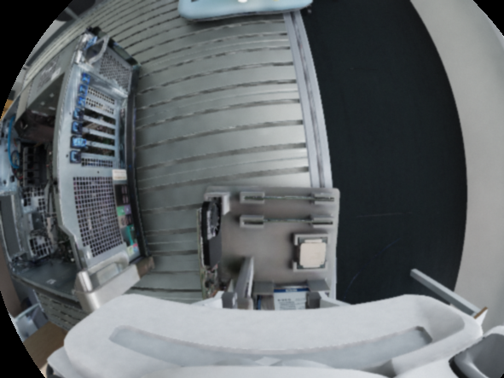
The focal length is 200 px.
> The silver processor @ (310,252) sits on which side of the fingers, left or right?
right
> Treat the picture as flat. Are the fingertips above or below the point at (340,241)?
below
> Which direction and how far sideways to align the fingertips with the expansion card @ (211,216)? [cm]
8.0 cm to the left
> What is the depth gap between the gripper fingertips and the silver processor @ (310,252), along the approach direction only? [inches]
approximately 6.2 in
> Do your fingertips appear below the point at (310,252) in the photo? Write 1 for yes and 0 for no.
1
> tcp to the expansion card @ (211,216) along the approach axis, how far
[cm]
approximately 9.9 cm
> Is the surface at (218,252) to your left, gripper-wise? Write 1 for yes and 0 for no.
1
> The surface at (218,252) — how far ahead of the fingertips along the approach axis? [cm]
approximately 12.6 cm
